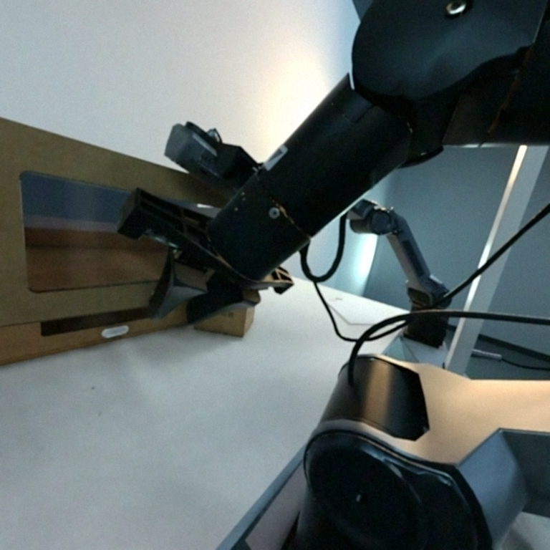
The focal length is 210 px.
Query: Camera distance of the point at (453, 350)?
Options: 34.1 centimetres | 97.9 centimetres | 165.9 centimetres | 57.8 centimetres
Result: 34.1 centimetres
Query: Check whether the distance from the camera to the point at (154, 413) exceeds 62 centimetres.
Options: Yes | No
Result: No
Query: Which object lies further away from the lens, the point at (208, 227) or the point at (362, 453)?
Options: the point at (362, 453) | the point at (208, 227)
Result: the point at (208, 227)
